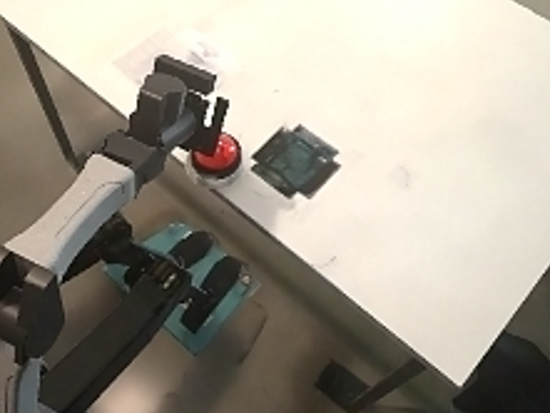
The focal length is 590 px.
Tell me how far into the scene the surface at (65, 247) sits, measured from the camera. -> approx. 2.2 ft
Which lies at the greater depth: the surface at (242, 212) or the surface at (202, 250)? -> the surface at (202, 250)
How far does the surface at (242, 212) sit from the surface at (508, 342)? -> approx. 3.5 ft
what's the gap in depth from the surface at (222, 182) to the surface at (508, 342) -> approx. 2.2 ft
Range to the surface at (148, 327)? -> approx. 4.0 ft
